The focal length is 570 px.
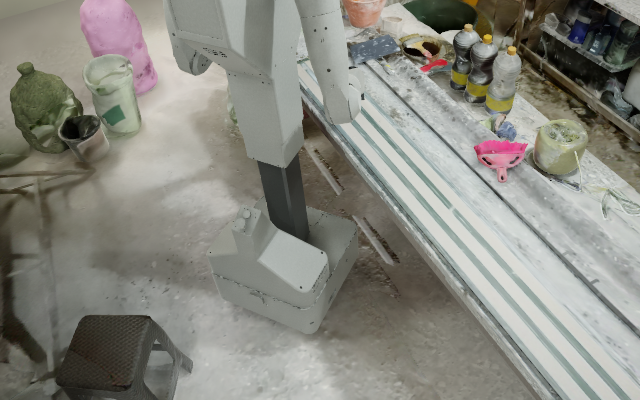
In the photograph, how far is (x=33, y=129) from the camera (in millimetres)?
3267

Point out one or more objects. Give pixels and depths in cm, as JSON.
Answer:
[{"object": "dark grey stool", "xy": [88, 368], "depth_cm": 196.6}, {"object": "green sack", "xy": [40, 125], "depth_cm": 325.5}, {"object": "long striped panel", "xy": [535, 299], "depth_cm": 167.2}]

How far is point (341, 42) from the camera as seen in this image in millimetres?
1577

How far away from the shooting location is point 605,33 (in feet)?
9.979

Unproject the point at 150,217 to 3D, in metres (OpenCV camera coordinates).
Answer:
(-0.893, 0.092, 3.026)

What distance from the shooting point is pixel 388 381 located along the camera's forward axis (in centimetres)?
232.1

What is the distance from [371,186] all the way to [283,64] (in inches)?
22.18

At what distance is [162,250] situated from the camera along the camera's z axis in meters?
2.867

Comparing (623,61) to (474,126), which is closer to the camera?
(474,126)

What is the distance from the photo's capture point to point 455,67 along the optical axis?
2.329 meters

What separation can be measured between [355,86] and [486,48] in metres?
0.627

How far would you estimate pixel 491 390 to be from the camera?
7.410 ft

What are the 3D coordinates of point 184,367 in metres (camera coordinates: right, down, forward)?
(-0.554, 0.684, 2.347)

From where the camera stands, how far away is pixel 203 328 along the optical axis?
2543 millimetres

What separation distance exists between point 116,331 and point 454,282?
119.2 centimetres

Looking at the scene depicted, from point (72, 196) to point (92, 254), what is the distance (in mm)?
473

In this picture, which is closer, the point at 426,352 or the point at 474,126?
the point at 474,126

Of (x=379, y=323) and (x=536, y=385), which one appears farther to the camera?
(x=379, y=323)
